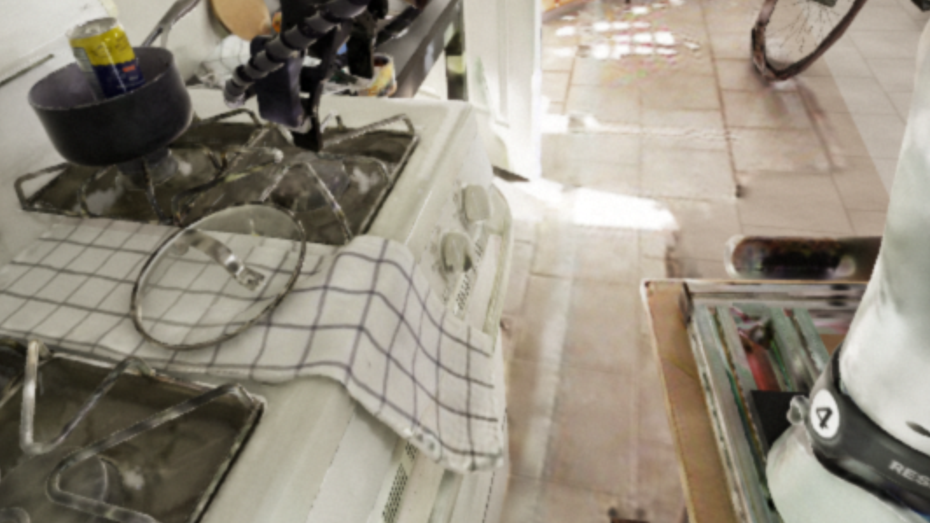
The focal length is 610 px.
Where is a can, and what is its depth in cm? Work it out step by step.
Pixel: (114, 58)
Opposite edges: (89, 21), (120, 94)
Size in the image = sqrt((120 - 89)**2 + (94 - 21)**2) = 79 px
Actual size ~ 8.8 cm
Depth = focal length * actual size / size in the image = 610 * 8.8 / 79 = 67.9 cm
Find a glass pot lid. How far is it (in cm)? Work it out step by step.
Pixel: (257, 244)
Opposite edges: (136, 330), (298, 222)
Size in the image = sqrt((298 - 136)**2 + (330 - 222)**2) = 195 px
Actual size ~ 16.5 cm
Depth = focal length * actual size / size in the image = 610 * 16.5 / 195 = 51.6 cm
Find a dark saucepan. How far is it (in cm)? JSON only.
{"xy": [81, 128], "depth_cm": 66.2}
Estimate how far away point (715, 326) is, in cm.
65.2
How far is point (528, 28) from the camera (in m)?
1.847
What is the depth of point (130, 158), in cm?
69.5
